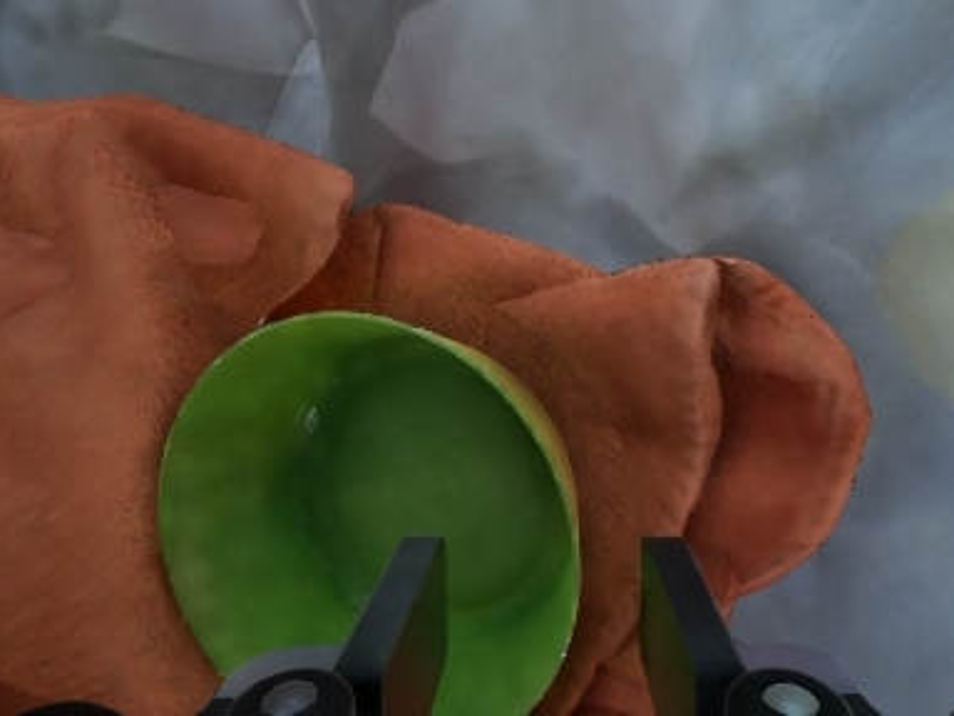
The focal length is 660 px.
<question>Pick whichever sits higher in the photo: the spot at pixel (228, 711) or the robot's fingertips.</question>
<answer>the robot's fingertips</answer>
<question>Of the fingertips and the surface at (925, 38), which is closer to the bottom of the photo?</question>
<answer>the fingertips</answer>
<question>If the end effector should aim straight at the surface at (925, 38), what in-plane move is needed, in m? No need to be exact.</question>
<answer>0.08 m right and 0.10 m up</answer>
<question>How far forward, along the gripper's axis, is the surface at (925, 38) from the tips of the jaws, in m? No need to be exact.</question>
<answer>0.05 m</answer>
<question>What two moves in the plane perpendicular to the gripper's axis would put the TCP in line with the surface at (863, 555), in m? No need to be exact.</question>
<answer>0.10 m right and 0.04 m down</answer>
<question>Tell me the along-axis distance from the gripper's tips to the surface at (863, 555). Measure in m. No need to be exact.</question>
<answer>0.10 m</answer>
